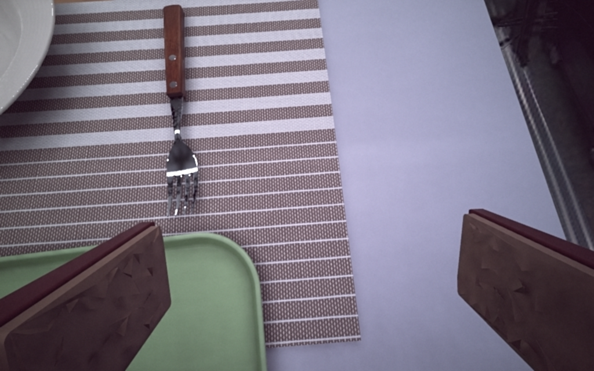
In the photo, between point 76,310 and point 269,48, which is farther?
point 269,48

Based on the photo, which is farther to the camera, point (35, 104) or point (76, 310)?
point (35, 104)

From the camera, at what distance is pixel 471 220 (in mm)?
66

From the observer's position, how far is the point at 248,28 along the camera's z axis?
0.26 m

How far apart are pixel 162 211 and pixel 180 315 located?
7.5 cm

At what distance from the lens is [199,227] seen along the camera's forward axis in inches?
8.11

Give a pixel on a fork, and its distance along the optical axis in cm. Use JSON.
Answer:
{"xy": [172, 29], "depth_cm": 24.3}

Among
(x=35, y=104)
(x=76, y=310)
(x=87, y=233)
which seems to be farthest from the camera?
(x=35, y=104)

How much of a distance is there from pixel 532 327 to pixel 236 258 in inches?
6.67

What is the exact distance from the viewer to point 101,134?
22.9cm

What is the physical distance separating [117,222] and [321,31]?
9.19 inches

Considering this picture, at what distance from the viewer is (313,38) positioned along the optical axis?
9.98 inches

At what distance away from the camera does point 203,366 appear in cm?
17.8

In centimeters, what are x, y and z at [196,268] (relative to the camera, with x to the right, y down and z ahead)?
(-6.9, 5.7, 19.5)

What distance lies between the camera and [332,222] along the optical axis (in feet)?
0.68

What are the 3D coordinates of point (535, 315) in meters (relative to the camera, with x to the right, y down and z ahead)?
(0.042, 0.023, 0.049)

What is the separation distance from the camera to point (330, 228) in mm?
205

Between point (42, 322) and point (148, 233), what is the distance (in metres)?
0.03
